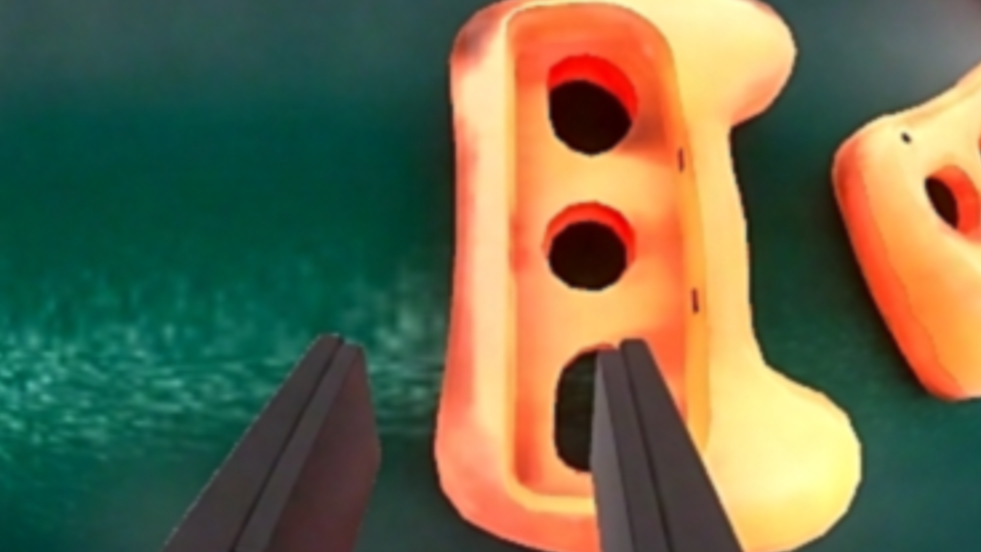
Input: How far must the fingertips go to be at the surface at column 838, row 318? [meters] Leave out the unit.
Output: 0.119
Input: How far must the fingertips go to be at the surface at column 454, row 1? [meters] Leave out the unit.
Output: 0.127
